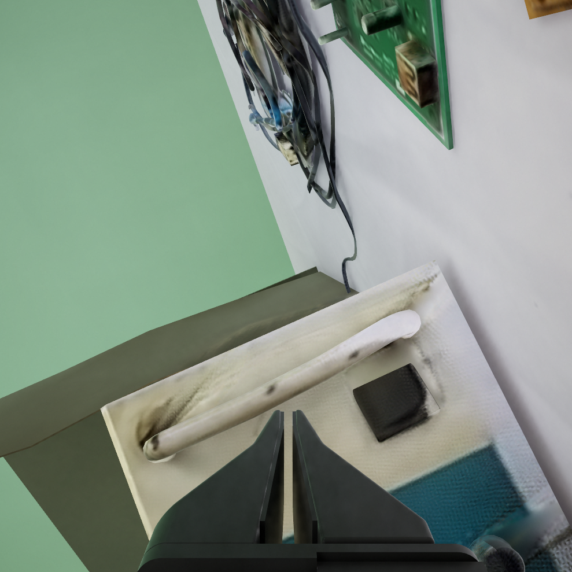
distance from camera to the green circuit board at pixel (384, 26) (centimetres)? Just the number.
21.9

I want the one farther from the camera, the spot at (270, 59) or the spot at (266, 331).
spot at (266, 331)

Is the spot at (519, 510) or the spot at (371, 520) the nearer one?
spot at (371, 520)

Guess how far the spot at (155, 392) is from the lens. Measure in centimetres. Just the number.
26.8

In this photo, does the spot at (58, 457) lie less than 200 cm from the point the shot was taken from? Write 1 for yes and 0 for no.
1

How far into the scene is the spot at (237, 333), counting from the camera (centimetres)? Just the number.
53.1

